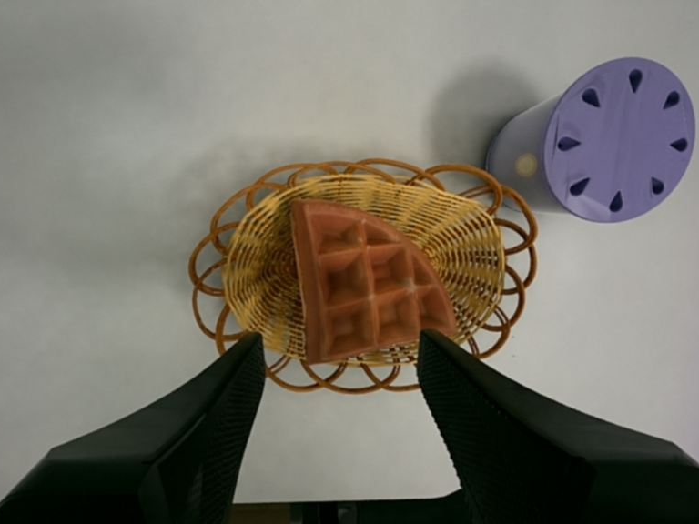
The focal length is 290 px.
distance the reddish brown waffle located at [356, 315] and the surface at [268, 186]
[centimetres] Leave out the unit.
7.6

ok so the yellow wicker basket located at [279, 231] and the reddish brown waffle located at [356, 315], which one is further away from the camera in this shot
yellow wicker basket

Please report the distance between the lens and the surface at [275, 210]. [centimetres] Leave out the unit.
15.2

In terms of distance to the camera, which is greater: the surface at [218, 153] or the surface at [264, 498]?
surface at [264, 498]

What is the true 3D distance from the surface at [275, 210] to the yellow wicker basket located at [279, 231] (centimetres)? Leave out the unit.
2.2

